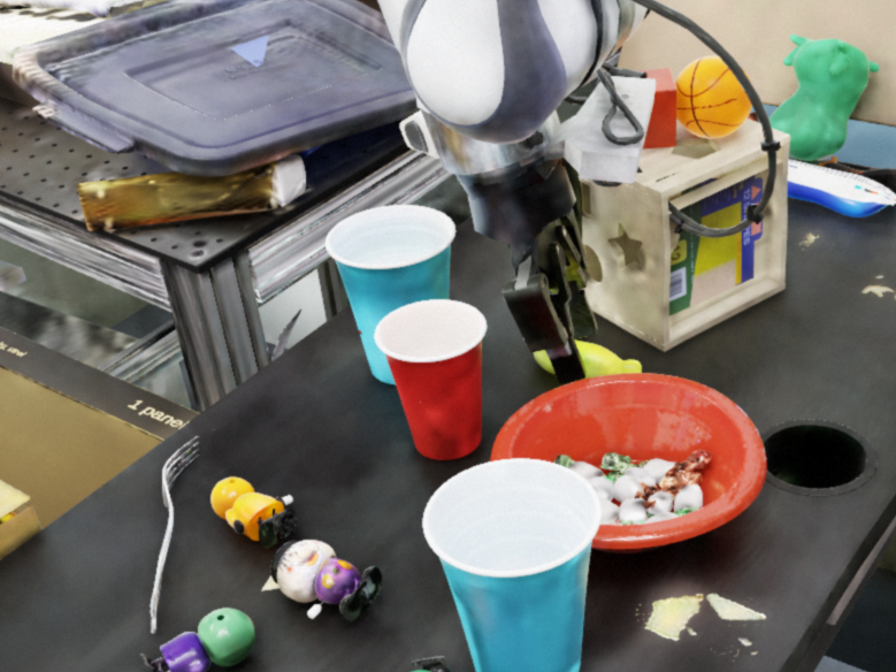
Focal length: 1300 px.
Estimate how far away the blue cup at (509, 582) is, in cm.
71.8
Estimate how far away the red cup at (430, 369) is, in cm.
92.4
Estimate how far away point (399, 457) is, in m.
0.940
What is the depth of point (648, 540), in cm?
77.9
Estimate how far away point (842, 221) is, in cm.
119.4
